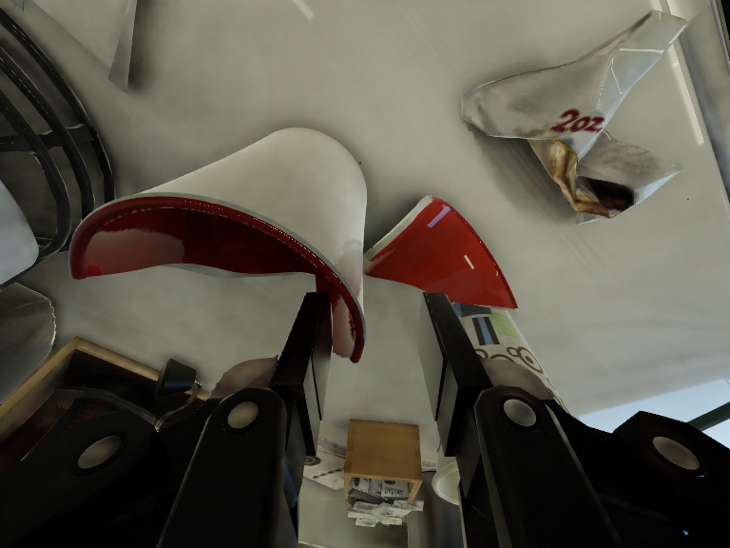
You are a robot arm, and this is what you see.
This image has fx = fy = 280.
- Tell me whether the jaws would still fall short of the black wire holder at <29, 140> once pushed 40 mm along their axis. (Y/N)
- Y
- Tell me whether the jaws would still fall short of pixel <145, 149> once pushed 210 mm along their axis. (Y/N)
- N
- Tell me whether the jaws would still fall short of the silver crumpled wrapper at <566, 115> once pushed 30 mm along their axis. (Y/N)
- Y
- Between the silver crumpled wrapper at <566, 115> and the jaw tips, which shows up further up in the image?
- the silver crumpled wrapper at <566, 115>
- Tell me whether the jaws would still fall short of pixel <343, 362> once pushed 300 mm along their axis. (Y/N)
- N
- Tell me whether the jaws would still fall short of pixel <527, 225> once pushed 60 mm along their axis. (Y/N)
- Y
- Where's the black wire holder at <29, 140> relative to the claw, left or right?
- left
